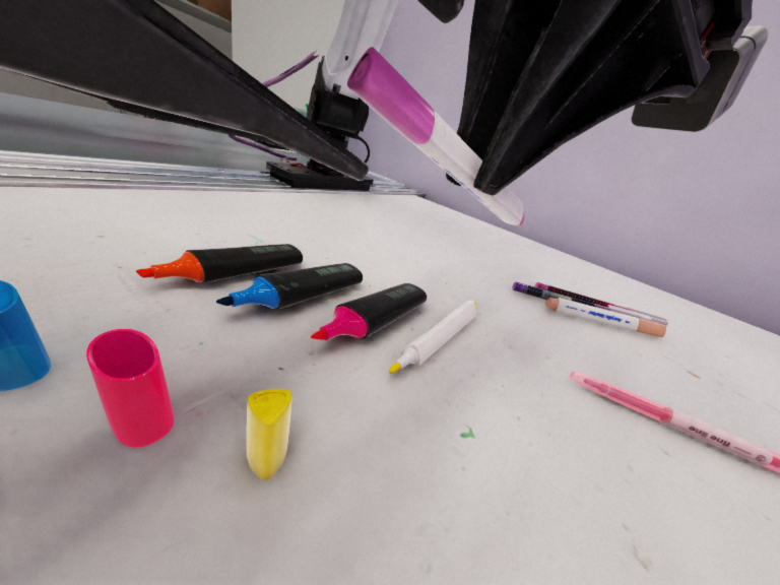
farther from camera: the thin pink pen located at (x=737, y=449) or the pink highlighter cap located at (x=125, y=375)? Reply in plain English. The more distant is the thin pink pen.
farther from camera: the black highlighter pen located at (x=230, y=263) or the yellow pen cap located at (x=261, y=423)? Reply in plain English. The more distant is the black highlighter pen.
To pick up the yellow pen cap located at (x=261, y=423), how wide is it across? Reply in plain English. Maybe 1.3 centimeters.
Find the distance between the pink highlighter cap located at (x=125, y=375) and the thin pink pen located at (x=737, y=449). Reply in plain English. ~28.8 centimeters
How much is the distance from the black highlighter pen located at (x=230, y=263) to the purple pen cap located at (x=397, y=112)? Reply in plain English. Roughly 14.5 centimeters.
